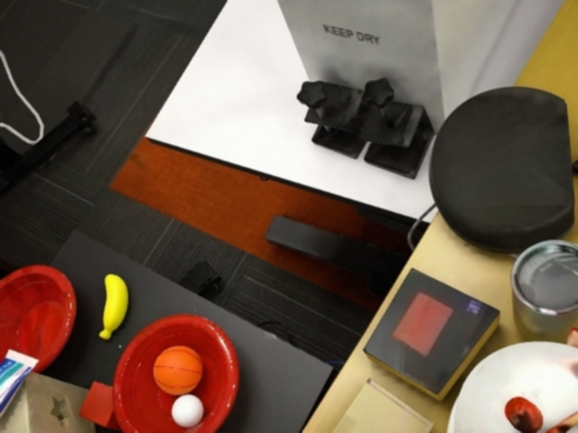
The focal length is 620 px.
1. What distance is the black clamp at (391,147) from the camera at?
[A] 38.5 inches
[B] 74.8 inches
A
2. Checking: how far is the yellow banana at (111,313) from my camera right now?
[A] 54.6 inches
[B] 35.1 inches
B
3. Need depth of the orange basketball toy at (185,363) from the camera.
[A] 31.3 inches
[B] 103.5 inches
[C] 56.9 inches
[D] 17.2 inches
A
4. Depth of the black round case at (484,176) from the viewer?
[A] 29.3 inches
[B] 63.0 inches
A
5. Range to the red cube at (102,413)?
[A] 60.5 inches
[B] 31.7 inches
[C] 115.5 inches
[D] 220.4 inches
B
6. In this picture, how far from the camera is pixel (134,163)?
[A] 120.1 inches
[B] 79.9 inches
B
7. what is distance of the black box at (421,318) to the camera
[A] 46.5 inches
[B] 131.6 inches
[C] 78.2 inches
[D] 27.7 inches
D
